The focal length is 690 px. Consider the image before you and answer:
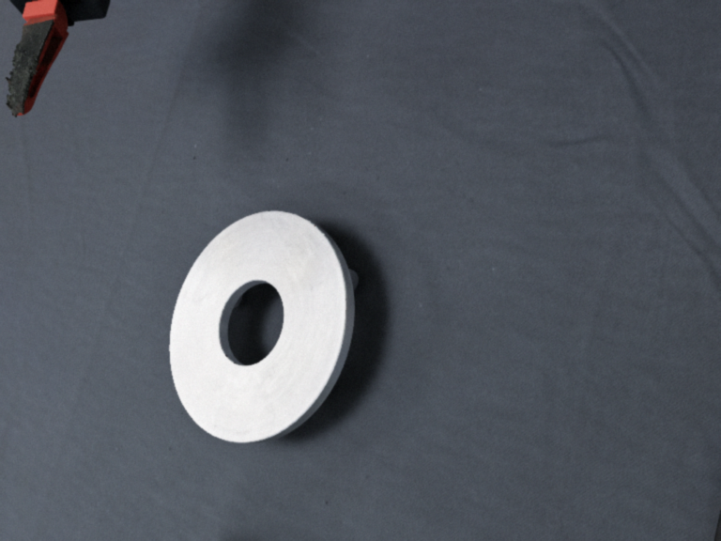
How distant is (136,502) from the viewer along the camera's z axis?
1.538ft

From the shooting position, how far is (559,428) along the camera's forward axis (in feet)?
1.060

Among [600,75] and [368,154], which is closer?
[600,75]

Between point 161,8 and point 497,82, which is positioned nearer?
point 497,82

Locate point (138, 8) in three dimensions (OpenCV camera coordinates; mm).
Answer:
(-201, -237, 625)

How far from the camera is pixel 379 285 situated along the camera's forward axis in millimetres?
401

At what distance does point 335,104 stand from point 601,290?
0.718 feet

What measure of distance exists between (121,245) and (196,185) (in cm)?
8.8

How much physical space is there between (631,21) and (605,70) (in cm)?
2.8

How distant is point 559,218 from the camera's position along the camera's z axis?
0.349 metres

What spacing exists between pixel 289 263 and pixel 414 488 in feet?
0.465

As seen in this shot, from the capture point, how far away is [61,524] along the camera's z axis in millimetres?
507

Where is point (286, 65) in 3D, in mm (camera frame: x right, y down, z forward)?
(-53, -147, 494)

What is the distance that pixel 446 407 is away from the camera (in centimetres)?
35.8

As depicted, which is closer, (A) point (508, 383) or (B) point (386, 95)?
(A) point (508, 383)

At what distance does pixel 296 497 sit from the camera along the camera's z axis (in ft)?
1.302

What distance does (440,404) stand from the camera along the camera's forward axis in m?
0.361

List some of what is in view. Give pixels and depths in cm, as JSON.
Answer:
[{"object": "silver carrier plate", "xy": [228, 395], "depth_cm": 39.9}]
